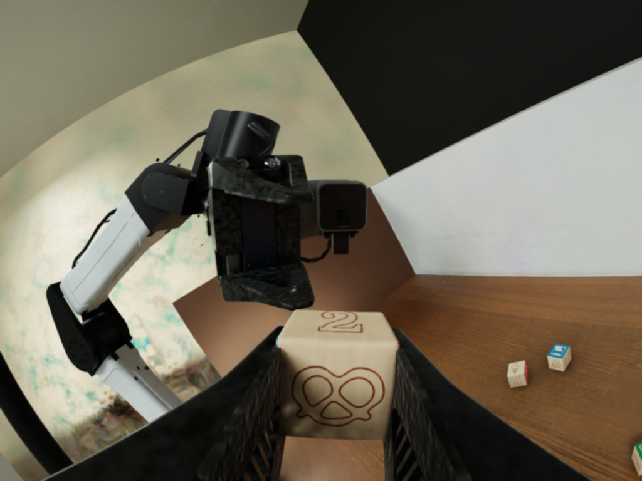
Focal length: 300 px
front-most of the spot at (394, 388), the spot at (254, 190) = the spot at (394, 388)
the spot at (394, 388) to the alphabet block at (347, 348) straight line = 1.6cm
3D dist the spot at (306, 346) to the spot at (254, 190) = 11.5cm
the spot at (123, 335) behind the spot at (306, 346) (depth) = 28.7cm
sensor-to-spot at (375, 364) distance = 6.7cm
